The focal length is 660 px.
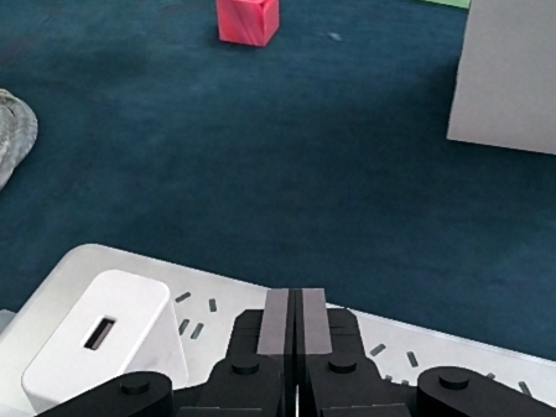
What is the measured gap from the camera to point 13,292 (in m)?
0.323

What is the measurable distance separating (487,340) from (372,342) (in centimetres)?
6.7

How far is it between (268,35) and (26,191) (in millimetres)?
218

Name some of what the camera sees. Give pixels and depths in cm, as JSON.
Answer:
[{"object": "tall white box", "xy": [539, 61], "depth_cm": 35.9}, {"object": "pink cube", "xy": [258, 12], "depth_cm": 48.0}]

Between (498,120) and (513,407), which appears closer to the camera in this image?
(513,407)

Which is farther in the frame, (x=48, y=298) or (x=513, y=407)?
(x=48, y=298)

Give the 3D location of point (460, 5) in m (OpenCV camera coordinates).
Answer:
(0.148, -0.165, 0.535)

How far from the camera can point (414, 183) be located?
1.233ft

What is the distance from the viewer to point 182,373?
0.241 m

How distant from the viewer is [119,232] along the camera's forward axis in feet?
1.157

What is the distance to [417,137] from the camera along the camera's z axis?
40.8cm

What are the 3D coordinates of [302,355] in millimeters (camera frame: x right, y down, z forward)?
(5, 28, 122)

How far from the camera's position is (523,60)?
1.186 ft

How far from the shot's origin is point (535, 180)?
14.78 inches

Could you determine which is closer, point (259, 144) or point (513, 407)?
point (513, 407)

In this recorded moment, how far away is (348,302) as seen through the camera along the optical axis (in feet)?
1.026

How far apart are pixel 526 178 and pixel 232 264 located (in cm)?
17.8

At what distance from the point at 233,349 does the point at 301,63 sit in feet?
1.213
